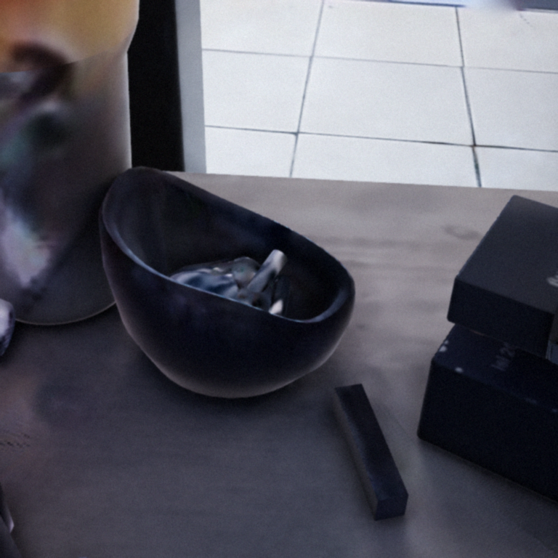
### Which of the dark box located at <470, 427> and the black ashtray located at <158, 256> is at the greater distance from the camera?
black ashtray

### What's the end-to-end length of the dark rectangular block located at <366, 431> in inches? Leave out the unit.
2.0

